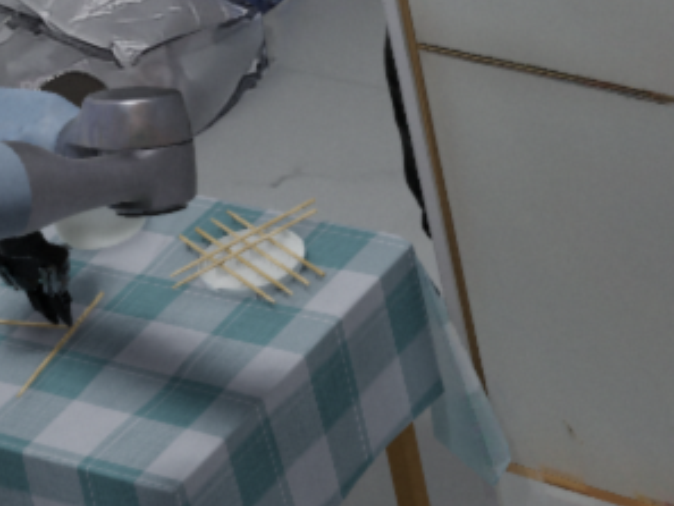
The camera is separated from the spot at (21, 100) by 3.07 metres.
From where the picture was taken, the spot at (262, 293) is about 3.43 metres away.
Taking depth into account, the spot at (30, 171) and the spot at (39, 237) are 0.53 metres apart.
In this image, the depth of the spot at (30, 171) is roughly 2.81 metres.
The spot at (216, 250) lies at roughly 3.51 metres from the camera.
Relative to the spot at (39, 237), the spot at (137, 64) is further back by 1.30 metres.
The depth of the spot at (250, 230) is 3.56 metres.
